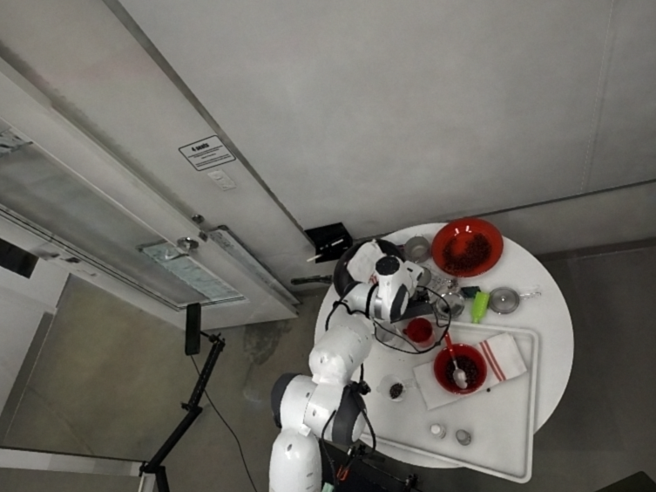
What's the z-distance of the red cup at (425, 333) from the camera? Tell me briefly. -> Close to 5 feet.
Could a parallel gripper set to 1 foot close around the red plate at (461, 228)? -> Yes
